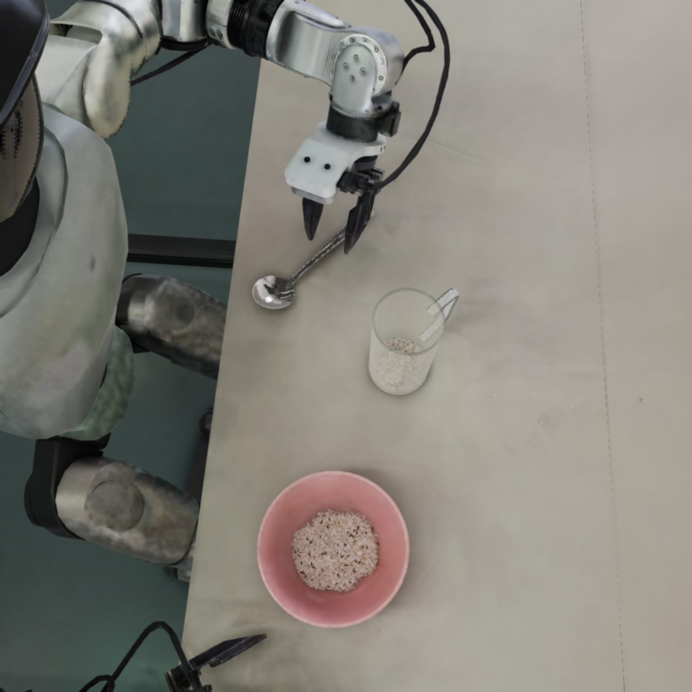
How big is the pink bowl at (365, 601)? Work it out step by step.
True span ≈ 13.4 cm
Edge pixels: (278, 604), (388, 494)
Apparent span = √((388 - 278)² + (604 - 494)²) = 156 px
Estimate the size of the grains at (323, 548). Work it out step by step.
True span ≈ 8.1 cm
Edge pixels: (292, 546), (378, 554)
Apparent span = √((378 - 292)² + (554 - 546)²) = 86 px
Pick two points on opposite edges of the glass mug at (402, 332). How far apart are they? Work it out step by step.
True span ≈ 6.2 cm
Edge pixels: (372, 320), (437, 347)
Apparent span = √((437 - 372)² + (347 - 320)²) = 70 px
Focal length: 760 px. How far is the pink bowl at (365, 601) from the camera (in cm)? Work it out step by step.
Distance = focal length · true span / apparent span = 760 · 13.4 / 156 = 65.3 cm
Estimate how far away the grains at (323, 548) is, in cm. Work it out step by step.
Distance = focal length · true span / apparent span = 760 · 8.1 / 86 = 71.6 cm
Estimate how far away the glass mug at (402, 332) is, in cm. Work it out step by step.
Distance = focal length · true span / apparent span = 760 · 6.2 / 70 = 67.3 cm
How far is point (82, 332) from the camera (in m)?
0.540
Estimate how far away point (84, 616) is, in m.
1.423
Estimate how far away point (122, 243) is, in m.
0.585
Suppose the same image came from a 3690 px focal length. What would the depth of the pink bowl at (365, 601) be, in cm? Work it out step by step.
Distance = focal length · true span / apparent span = 3690 · 13.4 / 156 = 317.0 cm
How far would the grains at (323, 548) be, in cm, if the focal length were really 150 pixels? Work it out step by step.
Distance = focal length · true span / apparent span = 150 · 8.1 / 86 = 14.1 cm
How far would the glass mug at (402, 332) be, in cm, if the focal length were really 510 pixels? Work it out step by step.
Distance = focal length · true span / apparent span = 510 · 6.2 / 70 = 45.2 cm
